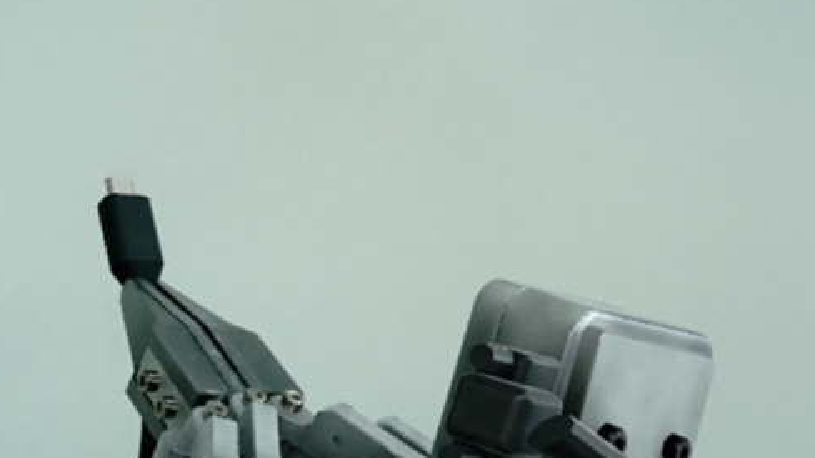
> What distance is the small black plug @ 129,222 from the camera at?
Approx. 309 millimetres.
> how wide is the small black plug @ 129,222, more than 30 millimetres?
No.
